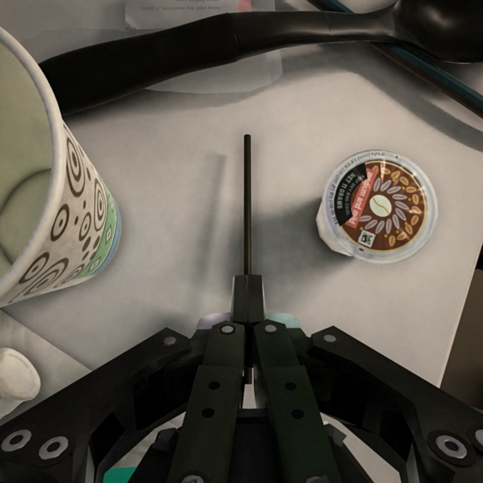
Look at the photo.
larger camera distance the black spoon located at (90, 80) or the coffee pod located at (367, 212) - The black spoon
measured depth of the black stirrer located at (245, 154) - 200 millimetres
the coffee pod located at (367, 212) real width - 50 millimetres
